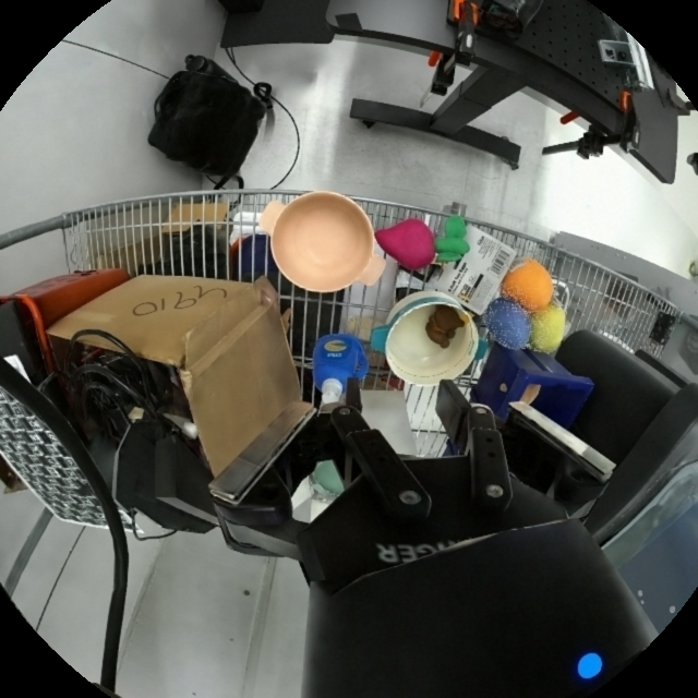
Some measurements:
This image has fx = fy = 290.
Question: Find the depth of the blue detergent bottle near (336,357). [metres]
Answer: Roughly 0.37 metres from the viewpoint.

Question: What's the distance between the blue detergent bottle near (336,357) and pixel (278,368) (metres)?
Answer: ~0.09 metres

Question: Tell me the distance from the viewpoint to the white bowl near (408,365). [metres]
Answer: 0.43 metres from the camera.

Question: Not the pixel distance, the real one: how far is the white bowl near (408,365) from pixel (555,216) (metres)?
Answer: Somewhere around 1.10 metres.

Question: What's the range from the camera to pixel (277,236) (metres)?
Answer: Depth: 0.32 metres.

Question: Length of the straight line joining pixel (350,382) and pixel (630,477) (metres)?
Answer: Roughly 0.33 metres in a straight line.

